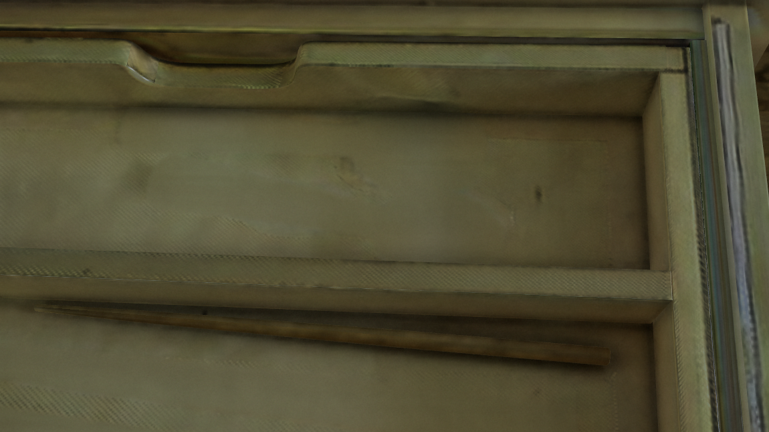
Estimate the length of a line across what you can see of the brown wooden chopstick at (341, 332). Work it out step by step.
Actual span: about 23.0 cm
Edge pixels: (34, 306), (610, 356)
Span in pixels = sqrt((610 - 34)^2 + (356 - 306)^2) = 578 px
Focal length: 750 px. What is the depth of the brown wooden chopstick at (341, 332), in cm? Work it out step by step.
Distance from the camera = focal length * actual span / span in pixels = 750 * 23.0 / 578 = 29.8 cm
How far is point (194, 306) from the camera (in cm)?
30.6
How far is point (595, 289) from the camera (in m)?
0.265
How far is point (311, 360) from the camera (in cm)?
29.5
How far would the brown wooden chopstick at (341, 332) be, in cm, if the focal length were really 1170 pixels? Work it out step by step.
Distance from the camera = focal length * actual span / span in pixels = 1170 * 23.0 / 578 = 46.6 cm
